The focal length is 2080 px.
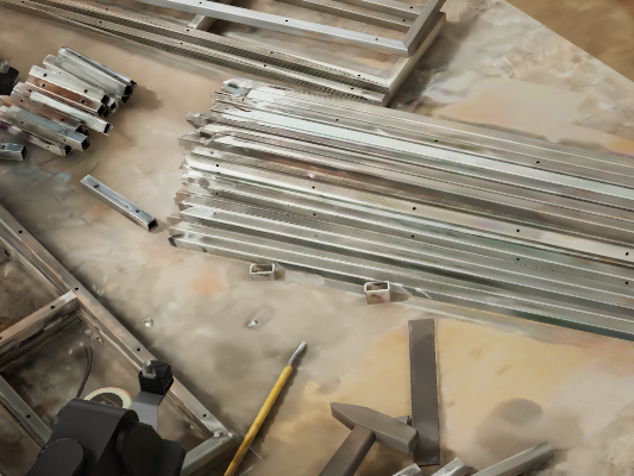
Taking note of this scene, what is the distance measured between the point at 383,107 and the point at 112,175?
35.5cm

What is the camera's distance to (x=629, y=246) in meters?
2.30

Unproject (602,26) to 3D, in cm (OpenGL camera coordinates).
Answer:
(54.7, 40.4, -397.1)

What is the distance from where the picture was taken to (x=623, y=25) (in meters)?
3.97

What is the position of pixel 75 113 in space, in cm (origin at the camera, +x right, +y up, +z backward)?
(-30.4, 15.6, -261.5)

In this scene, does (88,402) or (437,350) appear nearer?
(88,402)

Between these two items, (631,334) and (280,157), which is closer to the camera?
(631,334)

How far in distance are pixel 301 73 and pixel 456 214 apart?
0.39m

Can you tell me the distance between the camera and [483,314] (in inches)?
91.97

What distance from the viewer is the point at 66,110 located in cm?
262.3

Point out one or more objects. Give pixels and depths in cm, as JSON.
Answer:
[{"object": "short steel tube", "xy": [32, 124], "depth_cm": 262.6}]

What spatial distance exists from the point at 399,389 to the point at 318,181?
11.94 inches

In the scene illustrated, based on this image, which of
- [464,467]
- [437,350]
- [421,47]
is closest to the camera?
[464,467]

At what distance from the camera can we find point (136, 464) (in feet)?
6.30

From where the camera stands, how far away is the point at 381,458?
2208 millimetres

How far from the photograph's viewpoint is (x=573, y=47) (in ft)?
8.70

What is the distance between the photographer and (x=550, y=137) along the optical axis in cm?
253.6

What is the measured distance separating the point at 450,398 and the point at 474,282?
160 mm
